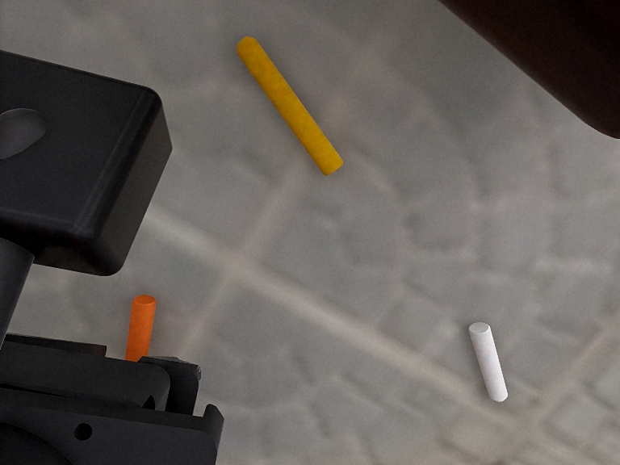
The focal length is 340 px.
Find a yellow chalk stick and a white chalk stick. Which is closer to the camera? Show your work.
Yellow chalk stick: at (280, 92), depth ≈ 14.7 cm
White chalk stick: at (496, 380), depth ≈ 19.2 cm
Comparison: 14.7 < 19.2
Closer: yellow chalk stick
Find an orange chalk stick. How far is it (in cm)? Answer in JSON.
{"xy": [143, 337], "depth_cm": 17.2}
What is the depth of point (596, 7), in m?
0.077
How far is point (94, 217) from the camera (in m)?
0.063
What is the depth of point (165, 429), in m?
0.080
